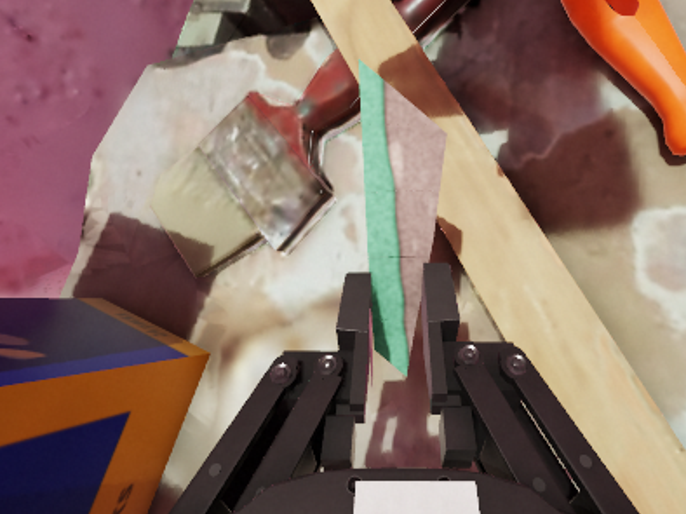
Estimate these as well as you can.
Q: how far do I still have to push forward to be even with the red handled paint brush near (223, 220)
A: 0.102 m
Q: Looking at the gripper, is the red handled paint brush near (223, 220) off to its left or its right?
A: Left
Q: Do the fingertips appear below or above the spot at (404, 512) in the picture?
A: Above
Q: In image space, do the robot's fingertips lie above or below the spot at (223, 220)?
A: Below
